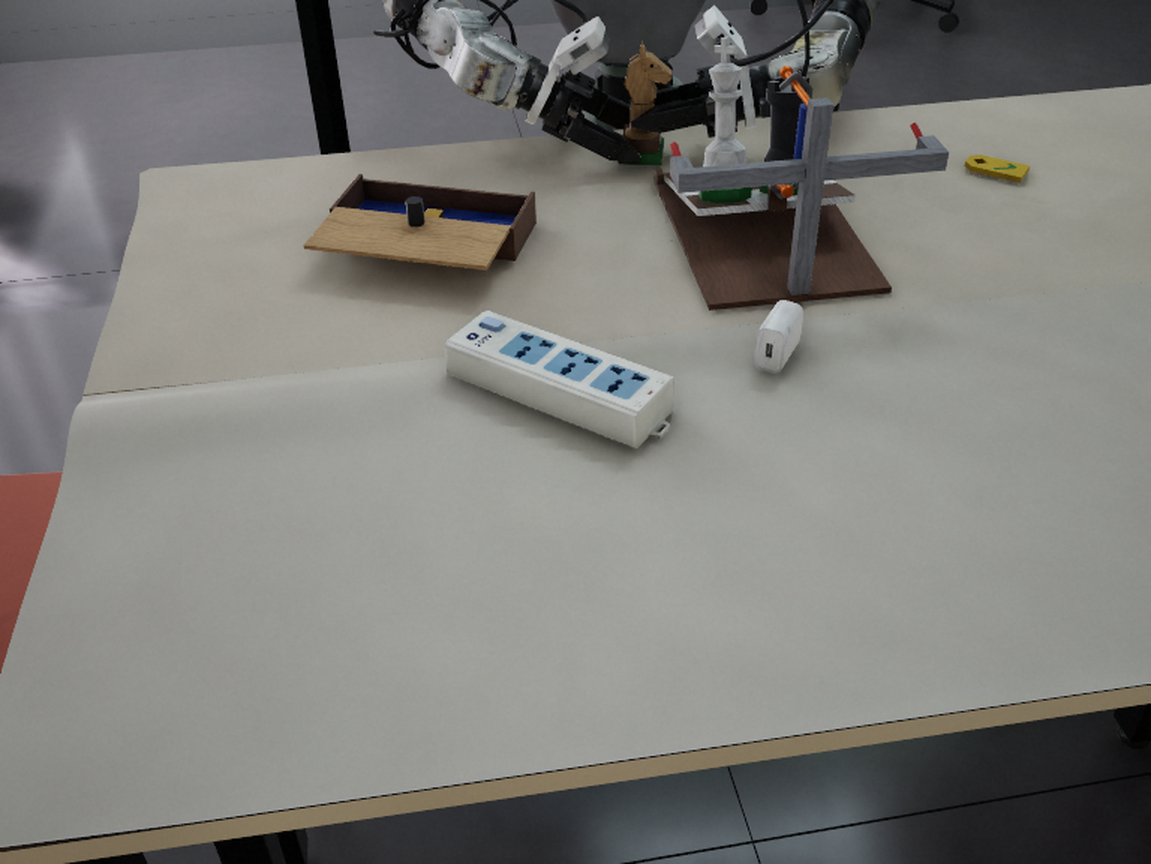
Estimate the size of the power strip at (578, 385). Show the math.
True span ≈ 18.0 cm
Endpoints: (448, 339), (666, 416)
Apparent span = √((666 - 448)² + (416 - 339)²) = 231 px
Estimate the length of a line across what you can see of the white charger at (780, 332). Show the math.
True span ≈ 5.9 cm
Endpoints: (758, 367), (798, 304)
Apparent span = √((798 - 758)² + (367 - 304)²) = 75 px
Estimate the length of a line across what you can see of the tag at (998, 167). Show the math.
True span ≈ 6.1 cm
Endpoints: (965, 160), (1026, 174)
Apparent span = √((1026 - 965)² + (174 - 160)²) = 63 px
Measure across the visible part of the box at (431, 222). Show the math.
True span ≈ 18.3 cm
Endpoints: (329, 212), (530, 233)
Apparent span = √((530 - 329)² + (233 - 212)²) = 202 px
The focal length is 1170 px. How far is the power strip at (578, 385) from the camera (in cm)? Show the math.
Distance from the camera = focal length · true span / apparent span = 1170 · 18.0 / 231 = 91.2 cm
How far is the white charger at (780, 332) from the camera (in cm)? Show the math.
Distance from the camera = focal length · true span / apparent span = 1170 · 5.9 / 75 = 92.0 cm
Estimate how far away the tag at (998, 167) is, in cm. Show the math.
Distance from the camera = focal length · true span / apparent span = 1170 · 6.1 / 63 = 113.3 cm
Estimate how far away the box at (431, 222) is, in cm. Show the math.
Distance from the camera = focal length · true span / apparent span = 1170 · 18.3 / 202 = 106.0 cm
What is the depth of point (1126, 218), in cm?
109.9
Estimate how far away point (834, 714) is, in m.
0.661
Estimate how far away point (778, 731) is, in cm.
65.3
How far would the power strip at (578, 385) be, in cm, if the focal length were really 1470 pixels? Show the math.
Distance from the camera = focal length · true span / apparent span = 1470 · 18.0 / 231 = 114.5 cm
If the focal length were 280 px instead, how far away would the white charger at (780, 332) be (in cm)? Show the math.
Distance from the camera = focal length · true span / apparent span = 280 · 5.9 / 75 = 22.0 cm
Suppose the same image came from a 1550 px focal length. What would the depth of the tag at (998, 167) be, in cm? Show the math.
Distance from the camera = focal length · true span / apparent span = 1550 · 6.1 / 63 = 150.1 cm
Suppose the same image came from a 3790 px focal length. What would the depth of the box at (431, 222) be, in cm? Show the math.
Distance from the camera = focal length · true span / apparent span = 3790 · 18.3 / 202 = 343.4 cm
